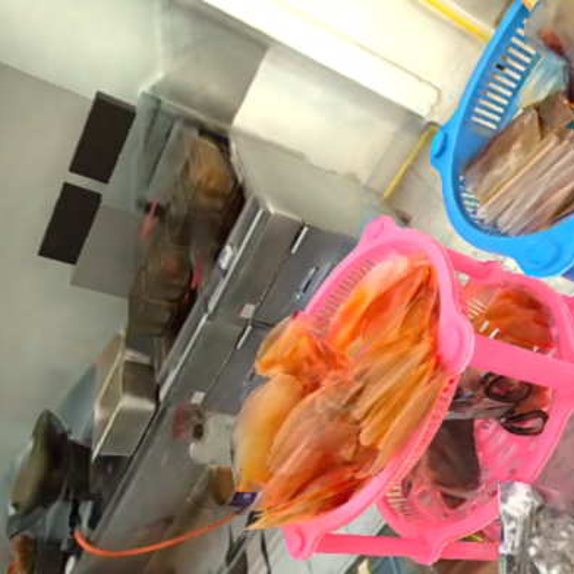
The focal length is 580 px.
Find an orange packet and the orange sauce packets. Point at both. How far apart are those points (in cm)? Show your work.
Orange packet: at (510, 312), depth ≈ 53.6 cm
Orange sauce packets: at (331, 460), depth ≈ 46.9 cm
Gap across the image ≈ 20.2 cm
Depth gap = 53.6 − 46.9 = 6.7 cm
Distance = √(gap across the image² + depth gap²) = √(20.2² + 6.7²) = 21.3 cm
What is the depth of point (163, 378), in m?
2.025
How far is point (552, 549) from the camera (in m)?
0.466
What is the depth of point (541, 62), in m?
0.430
